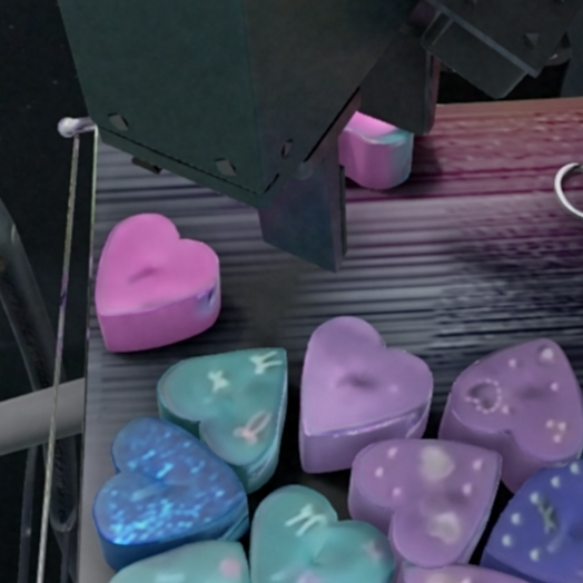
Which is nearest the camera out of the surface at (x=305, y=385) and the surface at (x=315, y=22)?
The surface at (x=315, y=22)
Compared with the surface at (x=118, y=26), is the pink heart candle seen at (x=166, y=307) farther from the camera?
Yep
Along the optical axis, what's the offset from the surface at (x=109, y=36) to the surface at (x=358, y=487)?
About 115 millimetres
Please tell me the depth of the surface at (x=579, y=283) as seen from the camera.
About 404 millimetres
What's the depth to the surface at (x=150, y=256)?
About 381 millimetres
